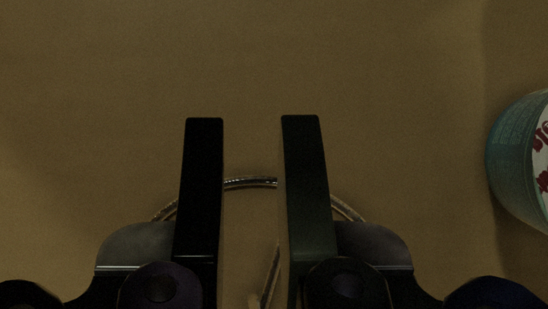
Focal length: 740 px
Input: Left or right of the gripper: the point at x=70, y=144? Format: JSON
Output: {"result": "left"}
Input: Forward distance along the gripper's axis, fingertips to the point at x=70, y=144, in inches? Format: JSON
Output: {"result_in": 7.4}
